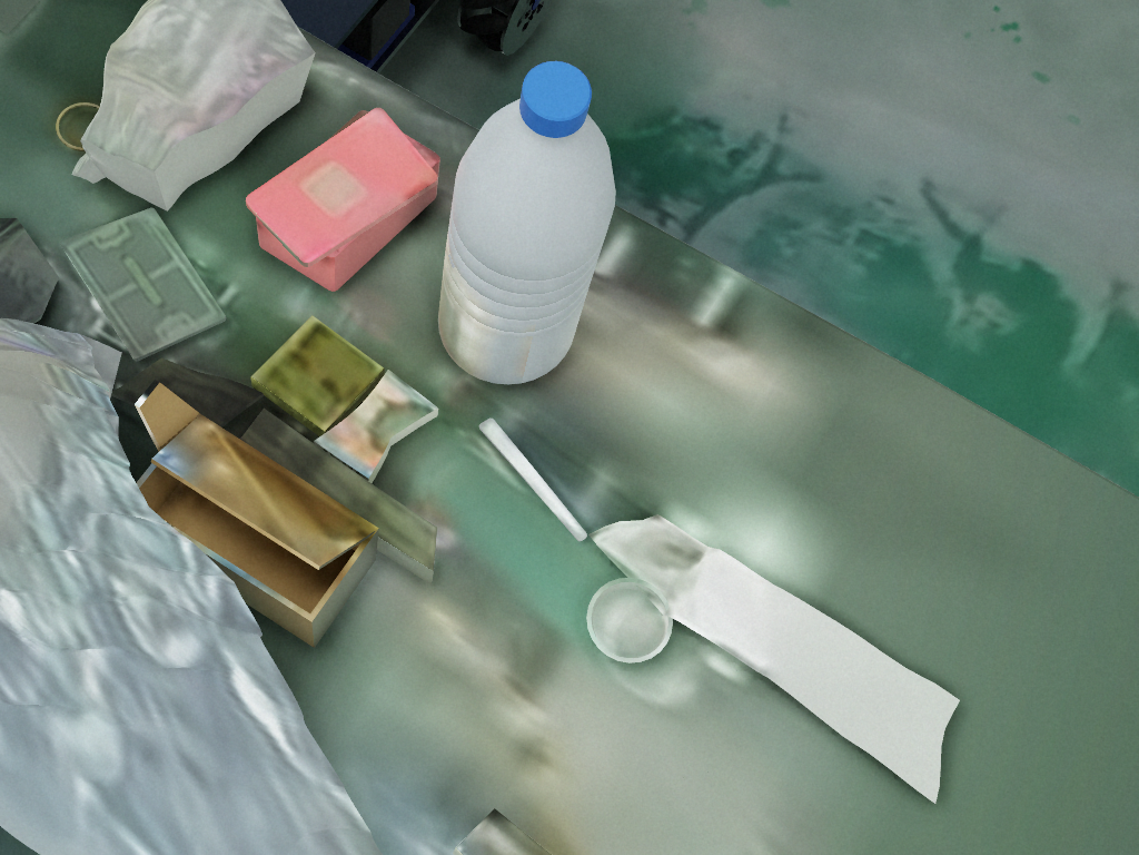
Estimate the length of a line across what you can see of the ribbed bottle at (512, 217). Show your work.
Actual size ≈ 7.8 cm
Edge pixels: (452, 198), (602, 246)
Apparent size = sqrt((602 - 452)^2 + (246 - 198)^2) = 157 px
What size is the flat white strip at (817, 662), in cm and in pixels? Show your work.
Actual size ≈ 21.6 cm
Edge pixels: (616, 522), (940, 747)
Apparent size = sqrt((940 - 616)^2 + (747 - 522)^2) = 394 px
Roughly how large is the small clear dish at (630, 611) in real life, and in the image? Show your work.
Actual size ≈ 4.7 cm
Edge pixels: (590, 600), (668, 639)
Apparent size = sqrt((668 - 590)^2 + (639 - 600)^2) = 87 px
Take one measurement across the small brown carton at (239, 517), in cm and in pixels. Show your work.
Actual size ≈ 12.6 cm
Edge pixels: (151, 458), (352, 592)
Apparent size = sqrt((352 - 151)^2 + (592 - 458)^2) = 242 px
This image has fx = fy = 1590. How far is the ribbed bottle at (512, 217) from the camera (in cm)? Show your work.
Distance from the camera = focal length * actual size / apparent size = 1590 * 7.8 / 157 = 79.0 cm
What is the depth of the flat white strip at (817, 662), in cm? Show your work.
Distance from the camera = focal length * actual size / apparent size = 1590 * 21.6 / 394 = 87.2 cm
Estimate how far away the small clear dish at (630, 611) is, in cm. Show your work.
Distance from the camera = focal length * actual size / apparent size = 1590 * 4.7 / 87 = 85.9 cm
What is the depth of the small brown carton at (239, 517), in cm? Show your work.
Distance from the camera = focal length * actual size / apparent size = 1590 * 12.6 / 242 = 82.8 cm
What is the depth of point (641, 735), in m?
0.859
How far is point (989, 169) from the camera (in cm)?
191.1
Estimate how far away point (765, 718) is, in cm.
87.0
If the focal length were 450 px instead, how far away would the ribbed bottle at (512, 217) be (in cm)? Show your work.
Distance from the camera = focal length * actual size / apparent size = 450 * 7.8 / 157 = 22.4 cm
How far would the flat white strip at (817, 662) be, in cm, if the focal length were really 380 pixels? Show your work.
Distance from the camera = focal length * actual size / apparent size = 380 * 21.6 / 394 = 20.8 cm
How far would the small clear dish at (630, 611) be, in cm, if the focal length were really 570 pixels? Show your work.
Distance from the camera = focal length * actual size / apparent size = 570 * 4.7 / 87 = 30.8 cm
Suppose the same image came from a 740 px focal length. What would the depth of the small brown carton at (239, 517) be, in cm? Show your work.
Distance from the camera = focal length * actual size / apparent size = 740 * 12.6 / 242 = 38.5 cm
